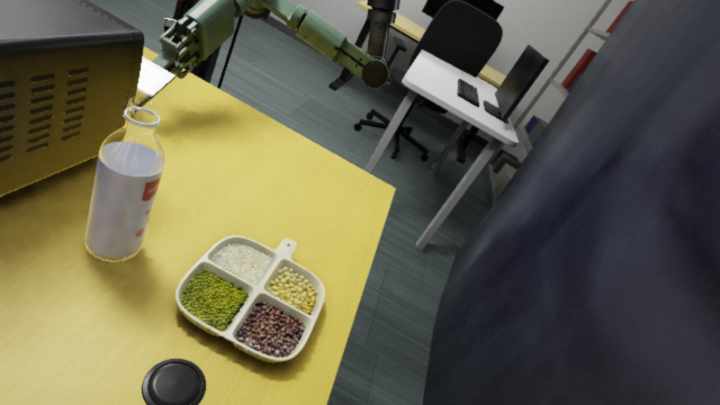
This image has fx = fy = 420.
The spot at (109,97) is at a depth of 52.3 cm.
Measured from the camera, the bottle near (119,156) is 40.7 cm away.
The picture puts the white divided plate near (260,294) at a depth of 52.0 cm.
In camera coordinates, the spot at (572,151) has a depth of 148.1 cm.
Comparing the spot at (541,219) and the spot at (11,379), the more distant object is the spot at (541,219).
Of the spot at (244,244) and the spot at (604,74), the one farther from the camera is the spot at (604,74).
